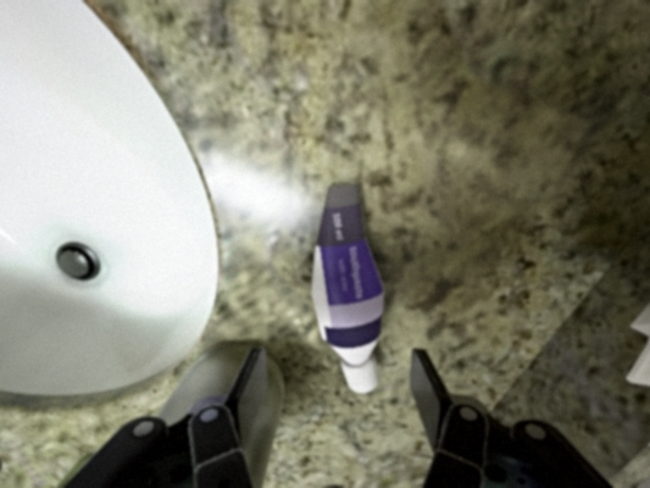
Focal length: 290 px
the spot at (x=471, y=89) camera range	0.152 metres.
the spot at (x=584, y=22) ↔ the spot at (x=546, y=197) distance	0.087 metres.
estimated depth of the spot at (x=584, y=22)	0.138 metres.
